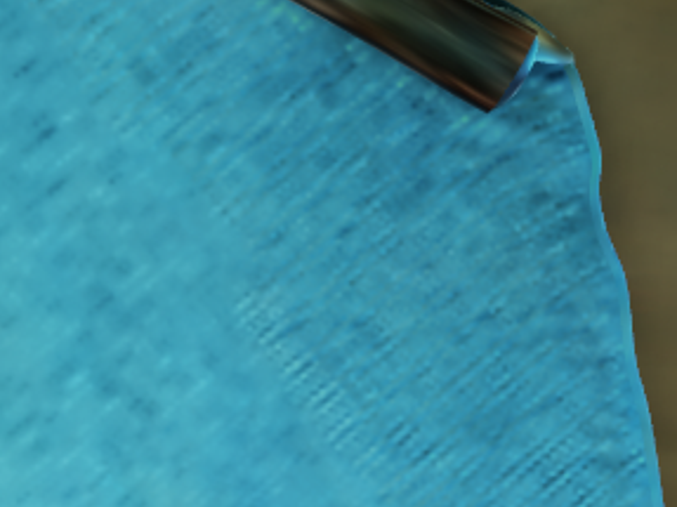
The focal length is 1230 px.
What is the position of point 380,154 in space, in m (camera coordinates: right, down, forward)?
(0.007, -0.017, 0.216)

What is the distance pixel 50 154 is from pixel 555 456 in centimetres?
10.1

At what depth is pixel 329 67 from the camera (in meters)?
0.215

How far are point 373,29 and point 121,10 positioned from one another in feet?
0.143

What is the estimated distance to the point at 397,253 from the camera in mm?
215

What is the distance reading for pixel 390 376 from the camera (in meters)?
0.213

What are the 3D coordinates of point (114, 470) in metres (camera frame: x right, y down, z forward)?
(-0.038, 0.037, 0.205)

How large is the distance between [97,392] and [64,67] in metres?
0.056

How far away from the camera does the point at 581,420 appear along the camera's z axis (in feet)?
0.712

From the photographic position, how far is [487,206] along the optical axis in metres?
0.217

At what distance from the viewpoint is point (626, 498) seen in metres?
0.217

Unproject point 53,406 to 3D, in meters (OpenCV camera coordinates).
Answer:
(-0.048, 0.026, 0.204)

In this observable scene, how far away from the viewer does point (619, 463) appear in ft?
0.713

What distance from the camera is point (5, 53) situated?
0.207m

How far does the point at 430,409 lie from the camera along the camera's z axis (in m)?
0.214
